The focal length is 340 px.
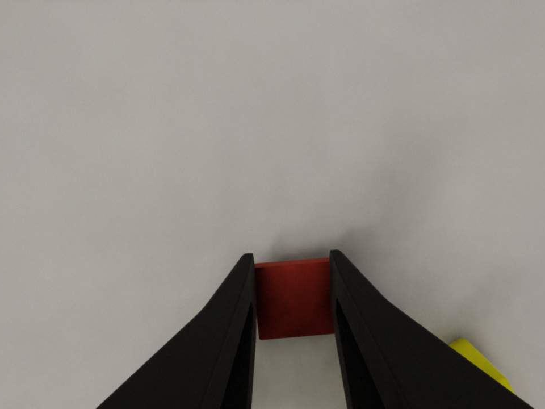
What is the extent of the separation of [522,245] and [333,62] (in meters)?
0.11

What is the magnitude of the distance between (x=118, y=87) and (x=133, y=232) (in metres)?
0.06

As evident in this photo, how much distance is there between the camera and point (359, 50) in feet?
0.42

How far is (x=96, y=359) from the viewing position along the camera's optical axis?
147 mm

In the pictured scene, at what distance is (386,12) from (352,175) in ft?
0.21

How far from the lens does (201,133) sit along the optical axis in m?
0.13

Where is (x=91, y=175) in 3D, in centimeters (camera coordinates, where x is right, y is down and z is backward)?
(-6.9, -1.1, -13.4)

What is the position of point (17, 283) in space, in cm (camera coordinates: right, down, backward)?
(-10.1, 3.1, -14.1)

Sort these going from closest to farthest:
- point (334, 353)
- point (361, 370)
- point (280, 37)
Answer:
point (361, 370) → point (280, 37) → point (334, 353)

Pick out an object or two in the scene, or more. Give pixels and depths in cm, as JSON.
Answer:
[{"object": "red square tile", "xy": [287, 308], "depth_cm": 11.0}]

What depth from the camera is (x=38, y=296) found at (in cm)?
14.2

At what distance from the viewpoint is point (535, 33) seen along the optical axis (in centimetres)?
12.6

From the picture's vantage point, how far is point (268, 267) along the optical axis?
0.353 ft

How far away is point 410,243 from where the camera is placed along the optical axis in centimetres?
14.0

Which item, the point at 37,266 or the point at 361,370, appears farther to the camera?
the point at 37,266

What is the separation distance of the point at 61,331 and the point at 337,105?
5.71 inches

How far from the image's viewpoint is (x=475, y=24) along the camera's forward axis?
0.412ft

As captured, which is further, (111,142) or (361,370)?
(111,142)
